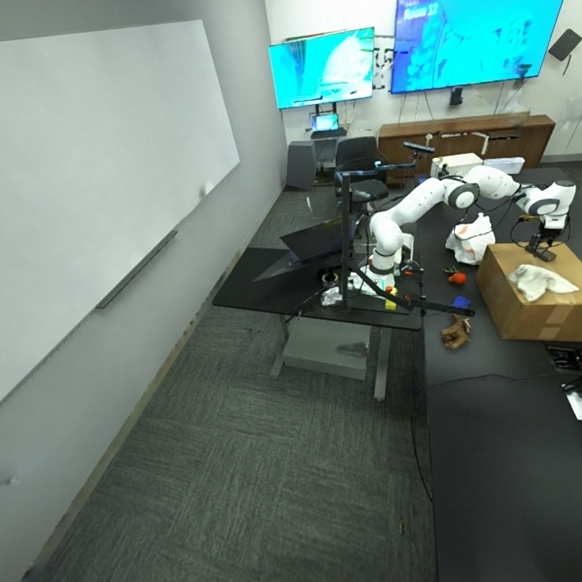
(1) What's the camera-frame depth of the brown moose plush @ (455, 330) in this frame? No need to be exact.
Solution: 1.5 m
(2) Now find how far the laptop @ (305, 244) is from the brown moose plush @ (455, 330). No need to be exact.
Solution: 0.9 m
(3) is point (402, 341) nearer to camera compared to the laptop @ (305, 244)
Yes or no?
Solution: No
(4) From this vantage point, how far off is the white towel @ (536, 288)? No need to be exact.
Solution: 1.3 m
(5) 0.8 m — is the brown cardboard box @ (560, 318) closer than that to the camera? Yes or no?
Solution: No
